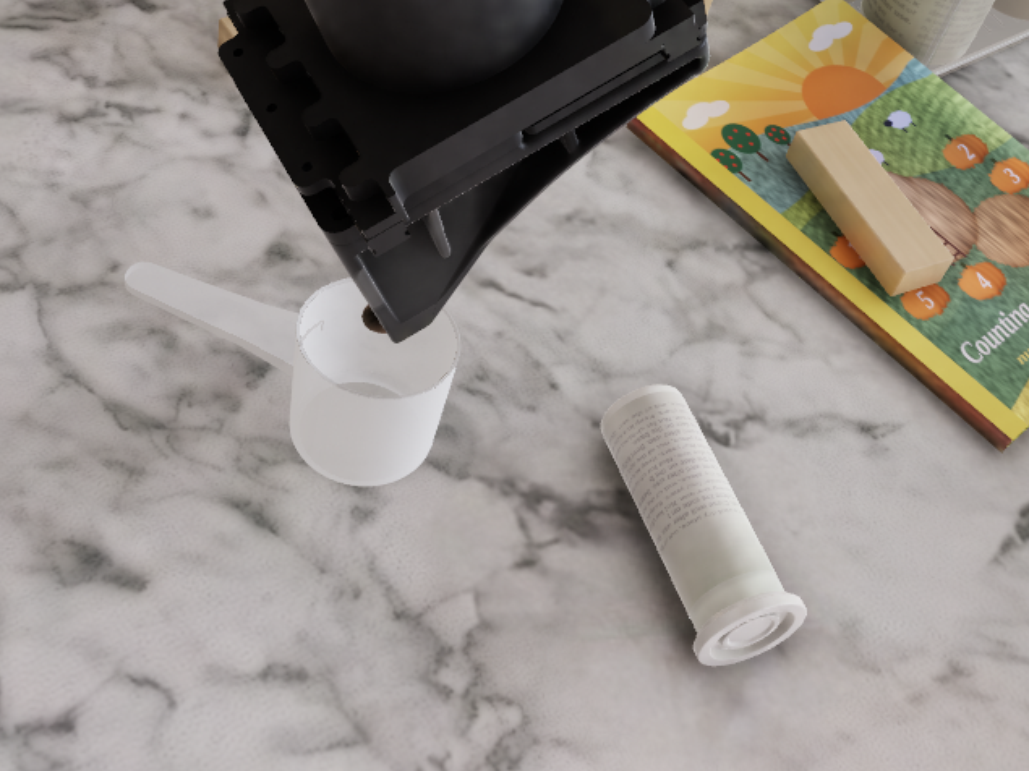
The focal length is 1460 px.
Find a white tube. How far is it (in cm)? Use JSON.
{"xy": [697, 532], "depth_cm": 43.2}
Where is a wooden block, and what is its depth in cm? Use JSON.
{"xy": [893, 250], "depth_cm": 53.2}
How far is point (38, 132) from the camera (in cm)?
50.3
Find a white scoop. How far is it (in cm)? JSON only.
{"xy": [334, 389], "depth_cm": 40.9}
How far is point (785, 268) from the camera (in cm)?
55.0
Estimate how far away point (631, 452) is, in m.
0.45
